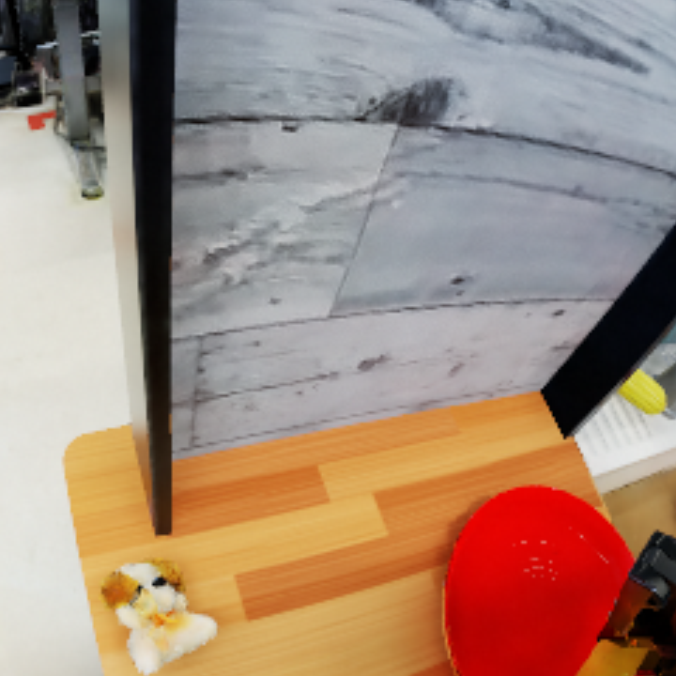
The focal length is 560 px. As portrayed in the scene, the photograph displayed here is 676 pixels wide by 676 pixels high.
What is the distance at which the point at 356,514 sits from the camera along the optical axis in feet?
1.14

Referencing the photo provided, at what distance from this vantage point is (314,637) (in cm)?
29.0

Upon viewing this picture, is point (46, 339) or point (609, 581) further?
point (46, 339)

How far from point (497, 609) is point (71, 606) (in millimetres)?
699

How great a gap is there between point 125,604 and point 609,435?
42.5 cm

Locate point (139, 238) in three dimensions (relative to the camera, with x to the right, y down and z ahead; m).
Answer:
(-0.054, -0.030, 0.149)

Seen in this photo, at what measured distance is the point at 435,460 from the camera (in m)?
0.39

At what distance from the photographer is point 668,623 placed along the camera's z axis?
224 millimetres

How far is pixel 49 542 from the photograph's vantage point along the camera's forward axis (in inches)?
30.75

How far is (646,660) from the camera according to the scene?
0.26 m

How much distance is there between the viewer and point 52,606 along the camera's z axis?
0.71 metres

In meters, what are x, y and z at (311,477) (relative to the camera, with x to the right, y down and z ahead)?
(-0.017, 0.090, 0.356)

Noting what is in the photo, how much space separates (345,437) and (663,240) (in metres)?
0.27

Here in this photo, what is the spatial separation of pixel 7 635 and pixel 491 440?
2.521 ft

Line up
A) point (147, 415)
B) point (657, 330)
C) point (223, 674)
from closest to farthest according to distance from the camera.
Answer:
point (147, 415)
point (223, 674)
point (657, 330)

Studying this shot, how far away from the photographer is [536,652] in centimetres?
31.7

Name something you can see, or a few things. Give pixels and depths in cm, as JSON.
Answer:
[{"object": "small plush dog", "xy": [145, 587], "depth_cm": 25.2}]

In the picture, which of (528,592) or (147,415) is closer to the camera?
(147,415)
